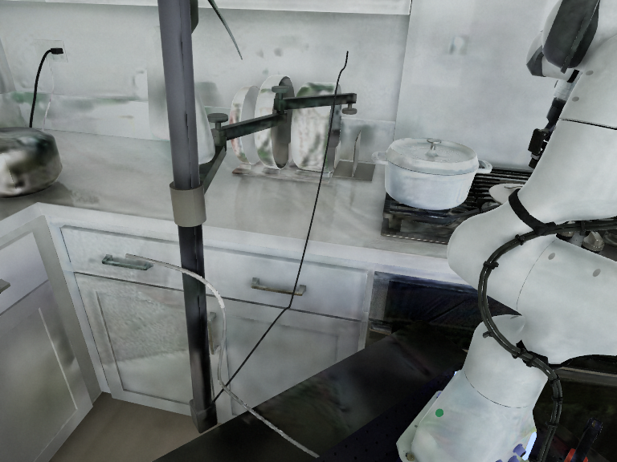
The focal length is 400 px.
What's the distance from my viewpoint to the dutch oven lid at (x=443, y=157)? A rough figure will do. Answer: 104 centimeters.
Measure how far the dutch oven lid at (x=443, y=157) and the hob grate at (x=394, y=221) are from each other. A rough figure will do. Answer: 22 centimeters.
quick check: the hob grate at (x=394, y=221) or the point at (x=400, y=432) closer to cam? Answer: The point at (x=400, y=432).
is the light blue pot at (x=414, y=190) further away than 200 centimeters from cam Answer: No.
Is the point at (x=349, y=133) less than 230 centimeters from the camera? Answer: Yes.
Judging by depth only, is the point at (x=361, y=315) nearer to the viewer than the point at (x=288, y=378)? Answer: Yes.
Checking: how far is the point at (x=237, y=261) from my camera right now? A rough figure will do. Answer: 108 centimeters.
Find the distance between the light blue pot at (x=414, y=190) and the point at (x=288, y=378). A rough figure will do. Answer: 71 centimeters.
